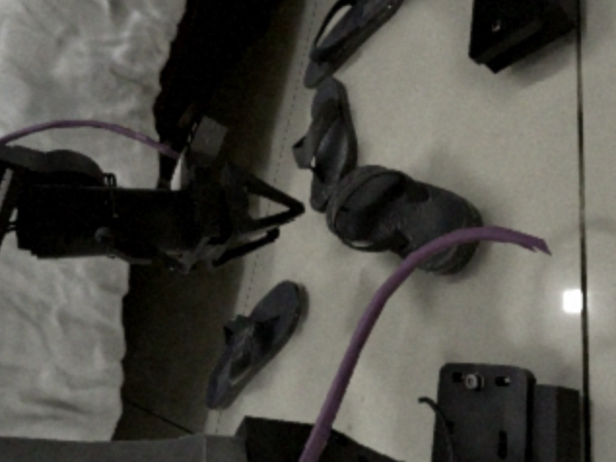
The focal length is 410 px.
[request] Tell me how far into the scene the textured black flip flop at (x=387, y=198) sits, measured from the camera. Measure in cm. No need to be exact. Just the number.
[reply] 46
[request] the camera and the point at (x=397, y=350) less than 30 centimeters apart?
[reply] No
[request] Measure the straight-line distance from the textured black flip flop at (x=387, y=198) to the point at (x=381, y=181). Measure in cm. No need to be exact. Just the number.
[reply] 3
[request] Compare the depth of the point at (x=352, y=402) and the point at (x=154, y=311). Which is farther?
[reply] point at (x=154, y=311)
